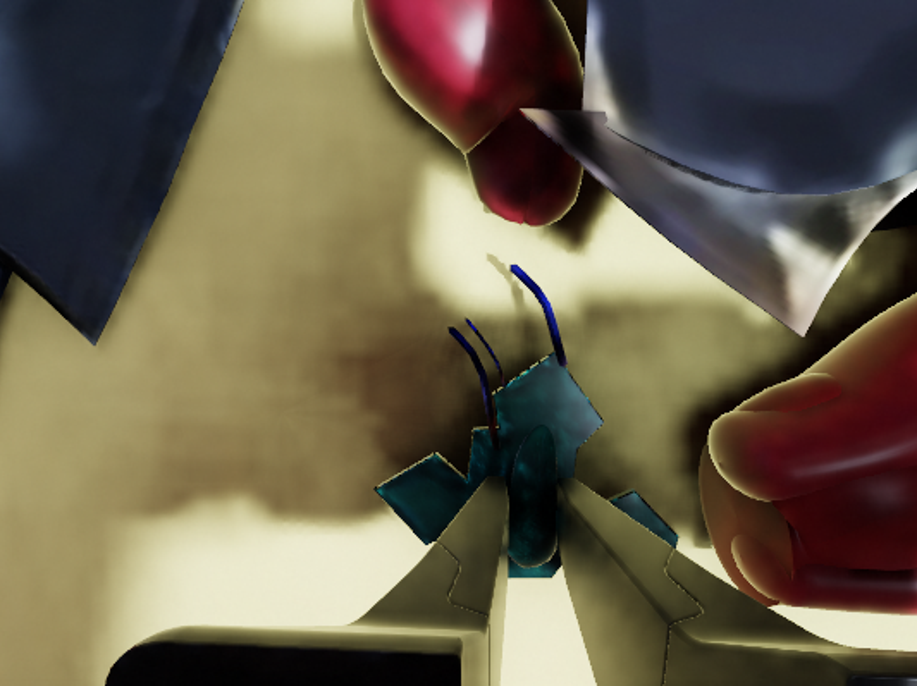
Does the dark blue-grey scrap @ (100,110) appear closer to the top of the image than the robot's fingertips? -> yep
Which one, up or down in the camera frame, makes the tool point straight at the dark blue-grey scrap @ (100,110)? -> up
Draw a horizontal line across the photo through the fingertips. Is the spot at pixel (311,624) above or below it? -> below
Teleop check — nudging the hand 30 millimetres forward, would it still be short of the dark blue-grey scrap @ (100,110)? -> nope
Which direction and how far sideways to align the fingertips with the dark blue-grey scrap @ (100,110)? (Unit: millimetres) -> left: 103
